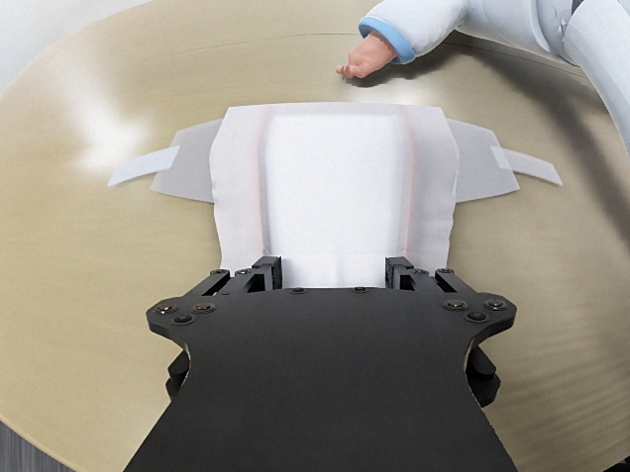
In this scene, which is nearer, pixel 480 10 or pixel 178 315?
pixel 178 315

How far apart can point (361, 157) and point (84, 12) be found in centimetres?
97.4

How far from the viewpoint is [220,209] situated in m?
0.164

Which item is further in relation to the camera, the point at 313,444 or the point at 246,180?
the point at 246,180

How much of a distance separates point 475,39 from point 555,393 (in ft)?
1.288

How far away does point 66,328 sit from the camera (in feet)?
0.455

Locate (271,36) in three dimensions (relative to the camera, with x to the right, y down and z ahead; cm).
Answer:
(-5.4, -23.1, 29.8)

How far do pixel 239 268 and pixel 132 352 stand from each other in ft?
0.248

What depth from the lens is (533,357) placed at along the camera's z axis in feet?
0.381

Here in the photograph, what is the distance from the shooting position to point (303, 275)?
0.139 metres

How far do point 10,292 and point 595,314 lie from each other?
16.03 inches

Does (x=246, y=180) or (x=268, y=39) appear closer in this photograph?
(x=246, y=180)

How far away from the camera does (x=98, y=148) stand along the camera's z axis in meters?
0.219

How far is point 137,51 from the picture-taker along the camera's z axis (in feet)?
1.087

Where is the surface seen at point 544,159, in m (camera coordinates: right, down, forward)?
(0.175, -0.059, 0.181)

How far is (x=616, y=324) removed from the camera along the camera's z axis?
11.4 centimetres

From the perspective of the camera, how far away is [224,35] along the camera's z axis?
1.035 ft
